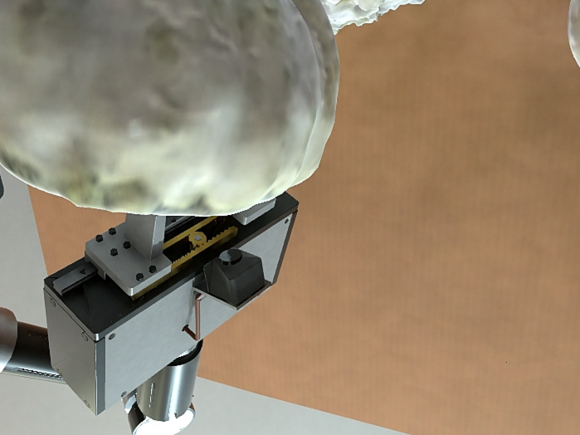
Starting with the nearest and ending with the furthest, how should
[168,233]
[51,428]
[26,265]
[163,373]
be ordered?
[168,233]
[163,373]
[26,265]
[51,428]

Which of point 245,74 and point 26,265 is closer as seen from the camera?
point 245,74

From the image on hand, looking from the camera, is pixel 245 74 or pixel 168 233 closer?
pixel 245 74

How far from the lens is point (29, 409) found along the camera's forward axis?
1272mm

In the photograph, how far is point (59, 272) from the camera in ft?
1.055

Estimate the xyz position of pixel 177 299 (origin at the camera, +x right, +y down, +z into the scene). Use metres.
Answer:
(-0.061, 0.045, 0.345)

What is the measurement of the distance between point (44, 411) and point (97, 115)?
1.252m

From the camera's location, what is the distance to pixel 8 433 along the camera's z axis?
4.384ft

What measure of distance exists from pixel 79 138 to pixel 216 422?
37.50 inches

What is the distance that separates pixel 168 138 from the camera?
153 mm

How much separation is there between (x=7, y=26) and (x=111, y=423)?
3.725ft

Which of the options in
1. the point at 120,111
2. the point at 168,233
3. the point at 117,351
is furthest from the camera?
the point at 168,233

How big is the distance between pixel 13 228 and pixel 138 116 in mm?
1066

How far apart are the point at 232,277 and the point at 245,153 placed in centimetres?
16.3

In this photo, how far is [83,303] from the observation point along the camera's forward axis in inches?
12.33

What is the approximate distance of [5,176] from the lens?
107.9cm

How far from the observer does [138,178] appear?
0.532 ft

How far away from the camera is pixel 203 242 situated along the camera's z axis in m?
0.347

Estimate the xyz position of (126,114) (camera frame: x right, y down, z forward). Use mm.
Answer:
(-39, -24, 149)

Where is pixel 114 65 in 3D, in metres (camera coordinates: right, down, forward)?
(-0.042, -0.036, 0.148)

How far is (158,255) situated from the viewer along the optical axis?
323 millimetres

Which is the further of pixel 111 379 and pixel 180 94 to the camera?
pixel 111 379

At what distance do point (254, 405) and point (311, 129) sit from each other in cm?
86.4
